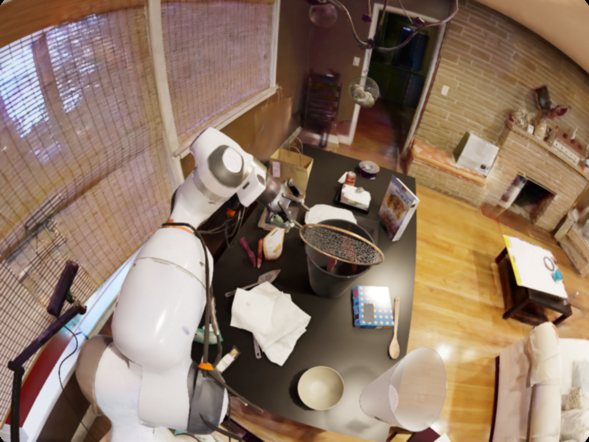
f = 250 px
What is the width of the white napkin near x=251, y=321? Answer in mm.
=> Around 162 mm.
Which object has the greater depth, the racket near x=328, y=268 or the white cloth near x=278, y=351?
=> The racket.
